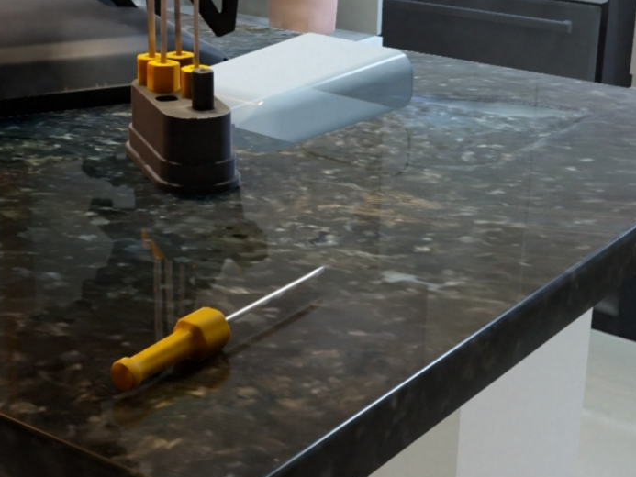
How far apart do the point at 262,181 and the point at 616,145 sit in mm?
230

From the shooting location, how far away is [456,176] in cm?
73.4

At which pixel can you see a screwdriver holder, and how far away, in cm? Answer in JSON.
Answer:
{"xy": [206, 167], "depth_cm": 69.0}

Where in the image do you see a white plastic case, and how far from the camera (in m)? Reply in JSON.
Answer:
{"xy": [303, 83], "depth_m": 0.780}

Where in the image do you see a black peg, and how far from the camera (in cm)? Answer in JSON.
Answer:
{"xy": [198, 83], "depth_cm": 69.0}

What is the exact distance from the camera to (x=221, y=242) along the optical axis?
2.061 feet

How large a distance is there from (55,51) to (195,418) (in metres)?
0.443

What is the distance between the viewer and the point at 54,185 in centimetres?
70.4

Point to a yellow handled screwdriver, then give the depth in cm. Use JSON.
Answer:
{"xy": [209, 323], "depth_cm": 50.4}

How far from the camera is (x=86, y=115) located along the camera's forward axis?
0.839 metres

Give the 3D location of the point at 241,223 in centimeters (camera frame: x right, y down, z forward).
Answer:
(-3.9, -0.8, 65.4)

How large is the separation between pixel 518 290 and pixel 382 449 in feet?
0.418

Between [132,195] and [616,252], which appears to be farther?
[132,195]

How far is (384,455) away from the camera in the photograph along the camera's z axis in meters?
0.489

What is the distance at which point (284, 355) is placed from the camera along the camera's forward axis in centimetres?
51.3

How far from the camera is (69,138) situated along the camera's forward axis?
2.583 ft

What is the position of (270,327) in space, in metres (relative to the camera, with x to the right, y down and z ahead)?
(-0.020, 0.037, 0.537)

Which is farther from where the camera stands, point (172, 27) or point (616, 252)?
point (172, 27)

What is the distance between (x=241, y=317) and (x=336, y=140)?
270mm

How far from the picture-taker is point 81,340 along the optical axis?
20.55 inches

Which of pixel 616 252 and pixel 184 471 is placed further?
pixel 616 252
